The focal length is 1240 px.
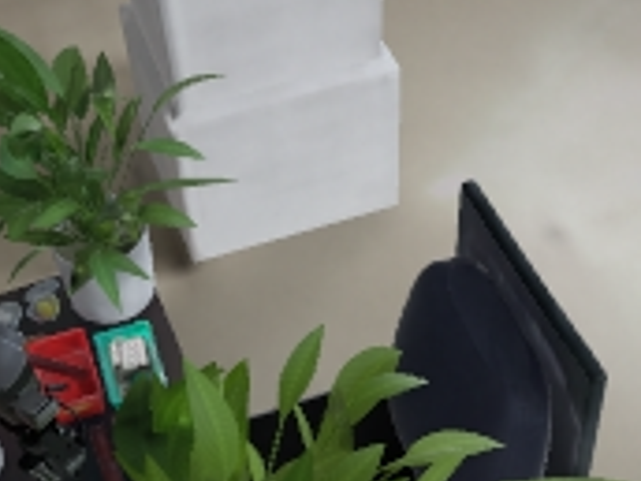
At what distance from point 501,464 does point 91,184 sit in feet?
2.510

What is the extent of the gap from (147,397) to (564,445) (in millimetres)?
748

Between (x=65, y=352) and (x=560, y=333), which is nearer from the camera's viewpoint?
(x=560, y=333)

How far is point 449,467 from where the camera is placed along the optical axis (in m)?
1.524

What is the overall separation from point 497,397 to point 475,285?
0.207 meters

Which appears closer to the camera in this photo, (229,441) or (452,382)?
(229,441)

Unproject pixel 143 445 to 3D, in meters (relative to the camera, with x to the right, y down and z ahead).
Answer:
(-0.204, 0.237, 1.414)

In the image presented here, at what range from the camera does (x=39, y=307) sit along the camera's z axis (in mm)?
2120

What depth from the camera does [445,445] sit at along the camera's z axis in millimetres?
1557

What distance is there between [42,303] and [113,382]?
0.225m

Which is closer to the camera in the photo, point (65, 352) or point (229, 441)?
point (229, 441)

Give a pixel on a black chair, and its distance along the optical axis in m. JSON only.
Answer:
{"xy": [497, 244], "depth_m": 1.929}

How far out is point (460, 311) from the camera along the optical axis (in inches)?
75.17

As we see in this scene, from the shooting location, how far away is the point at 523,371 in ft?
6.000

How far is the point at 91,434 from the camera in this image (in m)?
1.908

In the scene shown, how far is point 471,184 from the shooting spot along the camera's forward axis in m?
2.006

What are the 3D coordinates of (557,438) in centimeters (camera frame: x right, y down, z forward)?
(36.8, 30.7, 191.2)

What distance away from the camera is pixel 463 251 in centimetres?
209.1
